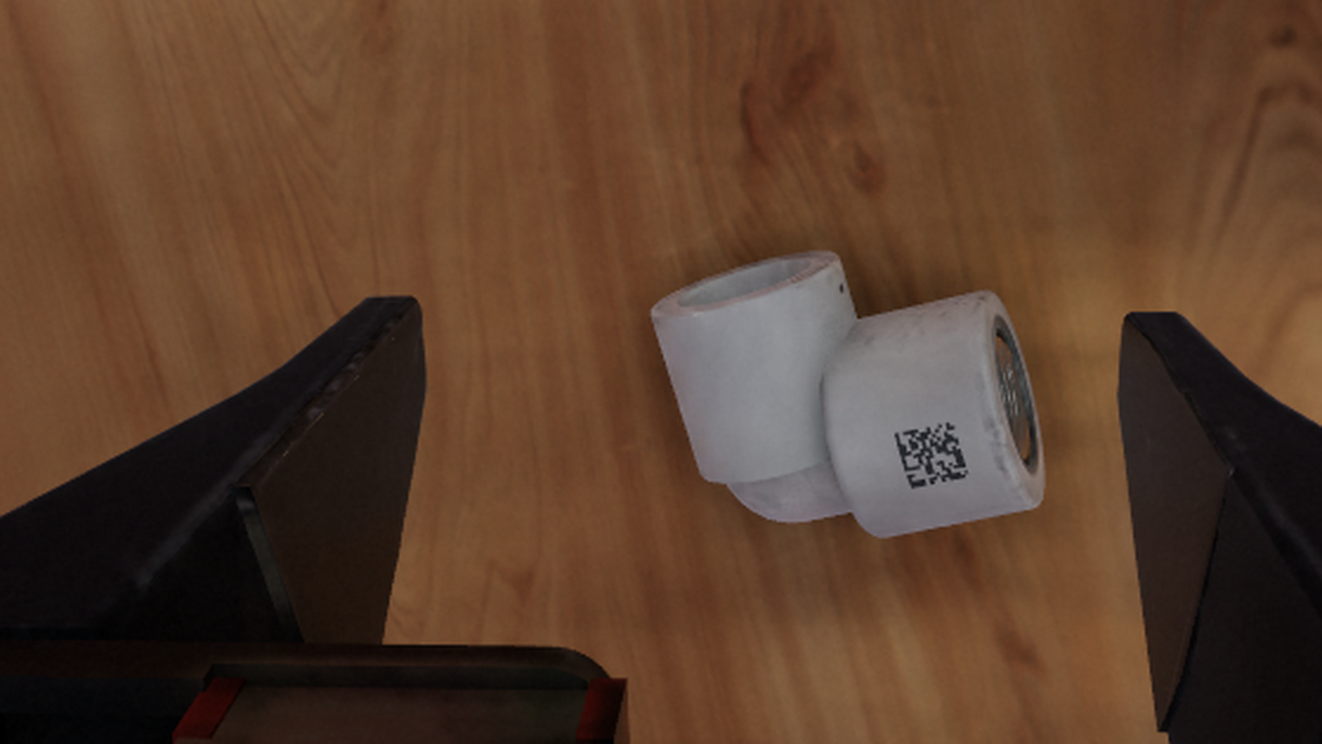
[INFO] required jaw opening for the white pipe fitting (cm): 6.1
